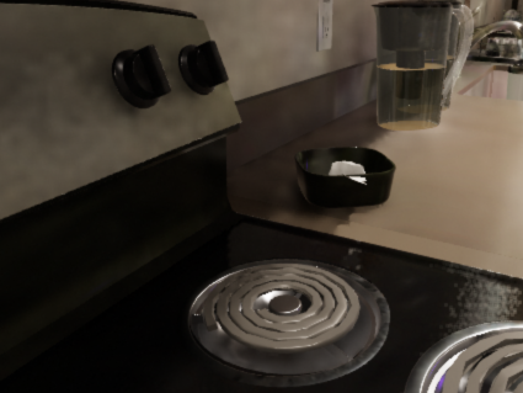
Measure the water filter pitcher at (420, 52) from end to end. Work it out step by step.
True size ≈ 26.4 cm
Edge pixels: (418, 0), (425, 129)
Apparent size = sqrt((425 - 418)^2 + (129 - 0)^2) = 129 px
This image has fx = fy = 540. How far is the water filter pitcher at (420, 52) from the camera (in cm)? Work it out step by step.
Distance from the camera = focal length * true size / apparent size = 540 * 26.4 / 129 = 110.5 cm
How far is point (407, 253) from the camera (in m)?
0.59
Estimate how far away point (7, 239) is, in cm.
40.9
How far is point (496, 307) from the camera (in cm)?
49.9
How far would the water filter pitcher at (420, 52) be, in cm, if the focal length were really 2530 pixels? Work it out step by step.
Distance from the camera = focal length * true size / apparent size = 2530 * 26.4 / 129 = 517.8 cm
